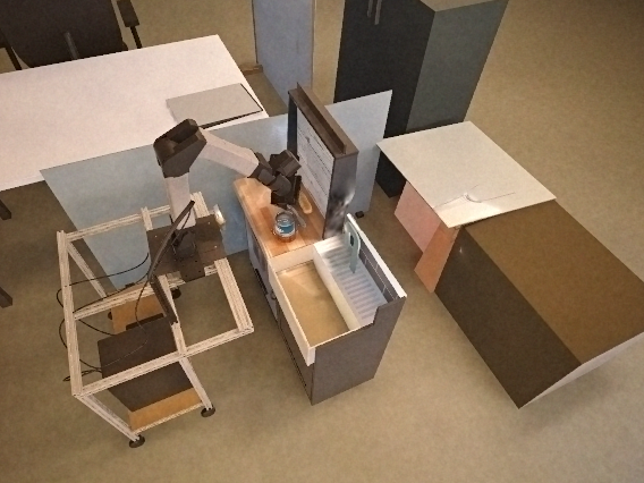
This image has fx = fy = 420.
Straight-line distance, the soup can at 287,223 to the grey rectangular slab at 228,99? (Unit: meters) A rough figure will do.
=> 0.6 meters
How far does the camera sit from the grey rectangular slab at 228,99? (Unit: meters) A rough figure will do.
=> The grey rectangular slab at 228,99 sits about 1.6 meters away.
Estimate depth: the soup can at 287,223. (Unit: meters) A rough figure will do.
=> Estimated at 1.4 meters.
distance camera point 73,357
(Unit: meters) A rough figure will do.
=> I'd say 1.1 meters.
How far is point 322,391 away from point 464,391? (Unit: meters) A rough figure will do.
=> 0.6 meters
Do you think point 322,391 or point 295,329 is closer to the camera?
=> Pretty sure it's point 295,329.
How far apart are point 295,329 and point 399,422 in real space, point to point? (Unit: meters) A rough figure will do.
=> I get 0.6 meters.
